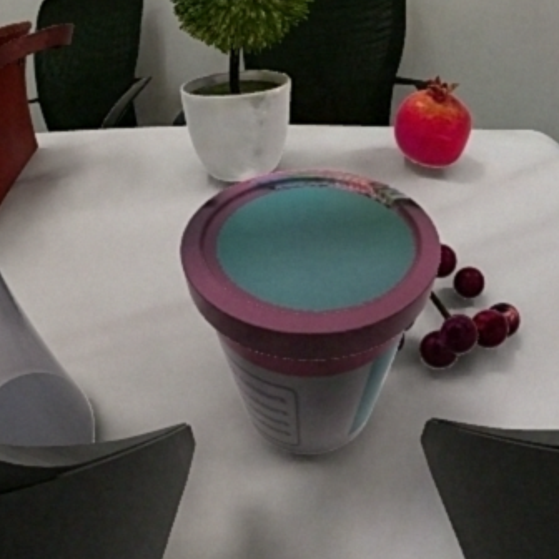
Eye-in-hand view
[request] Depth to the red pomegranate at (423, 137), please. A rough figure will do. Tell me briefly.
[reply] 28 cm, roughly.
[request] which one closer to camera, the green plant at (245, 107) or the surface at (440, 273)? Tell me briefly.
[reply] It's the surface at (440, 273).
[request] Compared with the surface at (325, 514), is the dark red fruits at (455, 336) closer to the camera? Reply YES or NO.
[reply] NO.
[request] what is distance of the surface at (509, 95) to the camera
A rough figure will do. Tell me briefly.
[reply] About 93 cm from the camera.
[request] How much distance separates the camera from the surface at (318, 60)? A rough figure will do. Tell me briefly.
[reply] Looks like 82 cm.
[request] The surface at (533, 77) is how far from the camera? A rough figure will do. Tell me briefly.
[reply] Roughly 87 cm.
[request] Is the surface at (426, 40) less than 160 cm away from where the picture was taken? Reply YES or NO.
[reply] YES.
